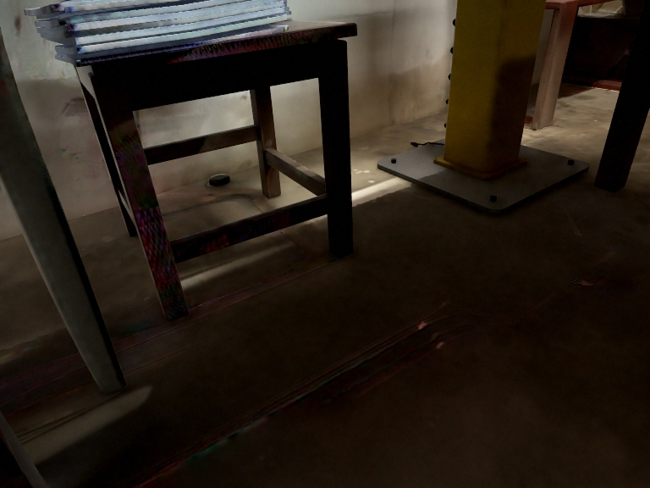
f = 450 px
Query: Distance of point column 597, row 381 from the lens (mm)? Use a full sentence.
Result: The distance from the camera to point column 597, row 381 is 659 millimetres.
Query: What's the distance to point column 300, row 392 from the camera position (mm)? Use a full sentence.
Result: The distance between the camera and point column 300, row 392 comes out to 669 millimetres.
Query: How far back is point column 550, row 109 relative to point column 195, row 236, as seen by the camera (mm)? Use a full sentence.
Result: From the camera, point column 550, row 109 is more distant than point column 195, row 236 by 820 millimetres.
